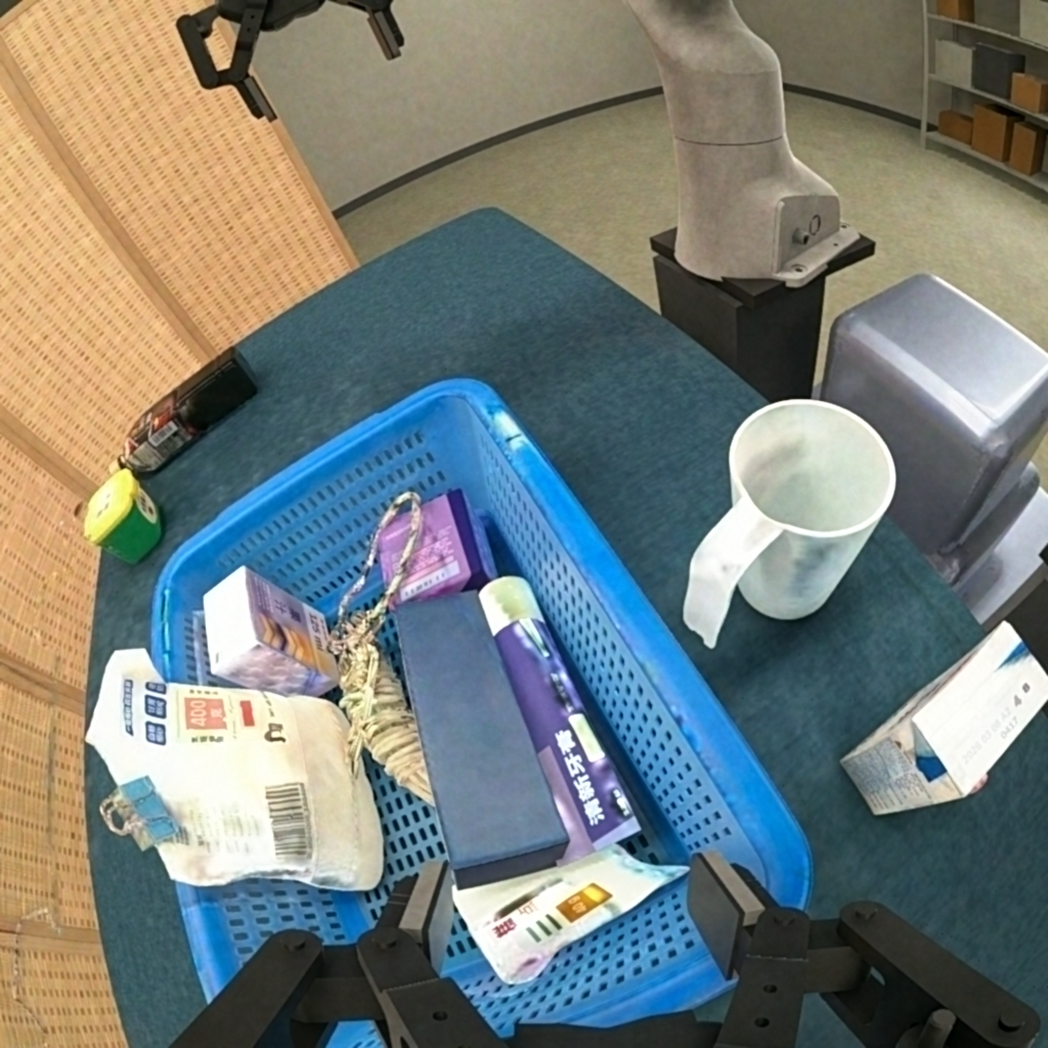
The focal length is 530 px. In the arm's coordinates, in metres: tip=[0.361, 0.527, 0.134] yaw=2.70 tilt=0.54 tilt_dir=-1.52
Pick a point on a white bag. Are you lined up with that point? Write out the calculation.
White bag: at (308, 825)
Where the gripper would land: (617, 867)
Gap right in the image: about -0.145 m
Gap up in the image: about 0.014 m
Image right, in the arm's axes = (cos(yaw), sin(yaw)) = (cos(2.70), sin(2.70)) = (-0.904, 0.427)
Image up, in the arm's axes = (-sin(yaw), cos(yaw)) = (-0.427, -0.904)
Move = gap right * image right + gap up * image up = -0.145 * (-0.904, 0.427) + 0.014 * (-0.427, -0.904) = (0.125, -0.075) m
Target = tip + move = (0.361, 0.527) + (0.125, -0.075) = (0.486, 0.452) m
Length of the move = sqrt(0.125^2 + (-0.075)^2) = 0.146 m
Lined up (within 0.02 m)? 0.146 >= 0.02, so no
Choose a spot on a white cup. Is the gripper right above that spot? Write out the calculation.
White cup: at (783, 491)
Where the gripper would land: (617, 867)
Gap right in the image: about 0.115 m
Gap up in the image: about 0.189 m
Image right, in the arm's axes = (cos(yaw), sin(yaw)) = (cos(2.70), sin(2.70)) = (-0.904, 0.427)
Image up, in the arm's axes = (-sin(yaw), cos(yaw)) = (-0.427, -0.904)
Move = gap right * image right + gap up * image up = 0.115 * (-0.904, 0.427) + 0.189 * (-0.427, -0.904) = (-0.185, -0.122) m
Target = tip + move = (0.361, 0.527) + (-0.185, -0.122) = (0.176, 0.405) m
Length of the move = sqrt((-0.185)^2 + (-0.122)^2) = 0.222 m
Lined up (within 0.02 m)? 0.222 >= 0.02, so no
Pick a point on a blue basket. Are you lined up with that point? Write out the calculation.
Blue basket: at (769, 852)
Where the gripper would land: (617, 867)
Gap right in the image: about 0.061 m
Gap up in the image: about 0.002 m
Image right, in the arm's axes = (cos(yaw), sin(yaw)) = (cos(2.70), sin(2.70)) = (-0.904, 0.427)
Image up, in the arm's axes = (-sin(yaw), cos(yaw)) = (-0.427, -0.904)
Move = gap right * image right + gap up * image up = 0.061 * (-0.904, 0.427) + 0.002 * (-0.427, -0.904) = (-0.056, 0.024) m
Target = tip + move = (0.361, 0.527) + (-0.056, 0.024) = (0.305, 0.551) m
Length of the move = sqrt((-0.056)^2 + 0.024^2) = 0.061 m
Lined up (within 0.02 m)? 0.061 >= 0.02, so no
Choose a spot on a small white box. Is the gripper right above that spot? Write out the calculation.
Small white box: at (899, 776)
Where the gripper would land: (617, 867)
Gap right in the image: about 0.131 m
Gap up in the image: about 0.020 m
Image right, in the arm's axes = (cos(yaw), sin(yaw)) = (cos(2.70), sin(2.70)) = (-0.904, 0.427)
Image up, in the arm's axes = (-sin(yaw), cos(yaw)) = (-0.427, -0.904)
Move = gap right * image right + gap up * image up = 0.131 * (-0.904, 0.427) + 0.020 * (-0.427, -0.904) = (-0.127, 0.038) m
Target = tip + move = (0.361, 0.527) + (-0.127, 0.038) = (0.234, 0.565) m
Length of the move = sqrt((-0.127)^2 + 0.038^2) = 0.133 m
Lined up (within 0.02 m)? 0.133 >= 0.02, so no
